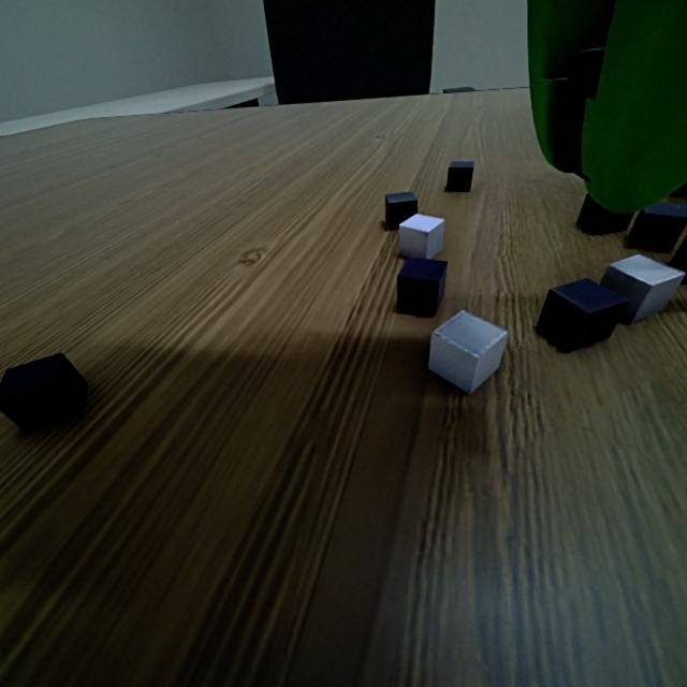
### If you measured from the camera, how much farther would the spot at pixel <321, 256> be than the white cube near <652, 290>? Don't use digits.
five centimetres

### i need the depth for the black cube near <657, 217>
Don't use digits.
ten centimetres

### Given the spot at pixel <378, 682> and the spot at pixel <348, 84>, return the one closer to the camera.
the spot at pixel <378, 682>

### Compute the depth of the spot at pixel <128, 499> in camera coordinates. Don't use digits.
six centimetres

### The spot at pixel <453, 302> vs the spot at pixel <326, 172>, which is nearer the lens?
the spot at pixel <453, 302>

